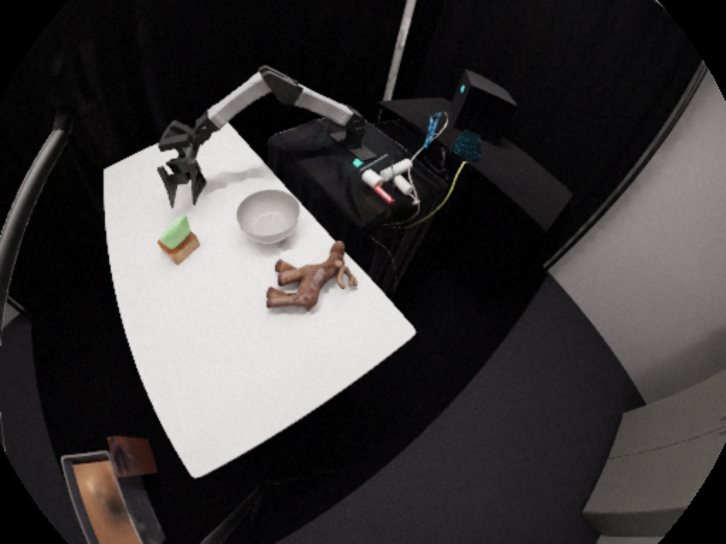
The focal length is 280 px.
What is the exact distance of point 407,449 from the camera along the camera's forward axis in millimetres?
1107

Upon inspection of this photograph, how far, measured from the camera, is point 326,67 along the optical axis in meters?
1.338

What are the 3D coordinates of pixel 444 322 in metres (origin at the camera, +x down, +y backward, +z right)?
(0.290, -1.529, 0.470)

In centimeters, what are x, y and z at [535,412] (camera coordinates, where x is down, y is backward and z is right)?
(84.9, -128.8, 103.7)

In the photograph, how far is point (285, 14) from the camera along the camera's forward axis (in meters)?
0.924

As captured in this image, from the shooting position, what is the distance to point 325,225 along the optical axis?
0.885 m

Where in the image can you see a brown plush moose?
(321, 274)

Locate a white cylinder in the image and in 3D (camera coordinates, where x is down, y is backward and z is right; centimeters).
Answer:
(377, 182), at (-26.9, -79.5, 4.4)

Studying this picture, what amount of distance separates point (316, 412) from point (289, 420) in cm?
75.0

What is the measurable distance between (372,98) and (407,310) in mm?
1554

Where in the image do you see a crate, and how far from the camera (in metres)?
(133, 480), 0.664 metres

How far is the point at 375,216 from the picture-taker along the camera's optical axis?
757mm

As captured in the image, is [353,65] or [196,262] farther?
[353,65]

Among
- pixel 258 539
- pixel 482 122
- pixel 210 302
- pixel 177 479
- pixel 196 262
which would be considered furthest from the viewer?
pixel 482 122

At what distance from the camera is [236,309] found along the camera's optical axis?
584 mm

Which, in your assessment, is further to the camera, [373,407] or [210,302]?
[373,407]

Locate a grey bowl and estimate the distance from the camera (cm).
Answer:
(282, 208), 75.2 cm

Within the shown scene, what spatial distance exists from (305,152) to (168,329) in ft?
2.272

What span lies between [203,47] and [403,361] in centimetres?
184.4

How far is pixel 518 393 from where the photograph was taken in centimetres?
134.9

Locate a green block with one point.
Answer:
(170, 233)

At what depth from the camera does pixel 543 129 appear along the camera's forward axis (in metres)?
1.380
